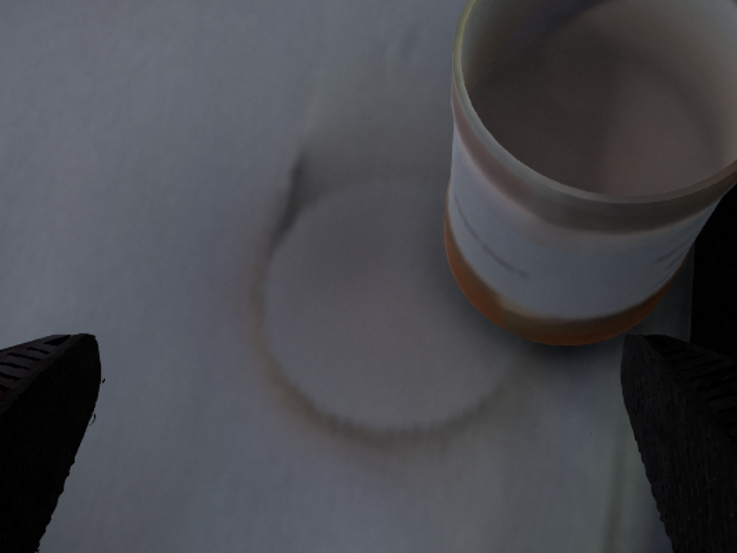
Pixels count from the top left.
How much is the distance from the cylindrical container at [548, 114] to the spot at pixel [282, 132]?
A) 4.9 cm B) 8.9 cm
Answer: B
From where the camera sits, does the spot at pixel [405, 314] lie nearer than the cylindrical container at [548, 114]?
A) No B) Yes
Answer: A
What's the distance to the spot at pixel [675, 498] from the camera position?
A) 12.8 cm B) 23.5 cm
Answer: A
What's the range from the camera to the spot at pixel [408, 32]?
A) 13.4 cm B) 28.9 cm C) 9.2 cm D) 19.7 cm
Answer: B
Estimate depth: the spot at pixel [419, 57].
A) 47.9 cm B) 28.5 cm
Answer: B
From the spot at pixel [600, 362], how far is the spot at pixel [408, 32]?
A) 7.3 cm B) 4.7 cm C) 11.6 cm
Answer: C
How far is the spot at pixel [282, 132] from where the picture was taken?
A) 27.8 cm B) 52.7 cm
Answer: A
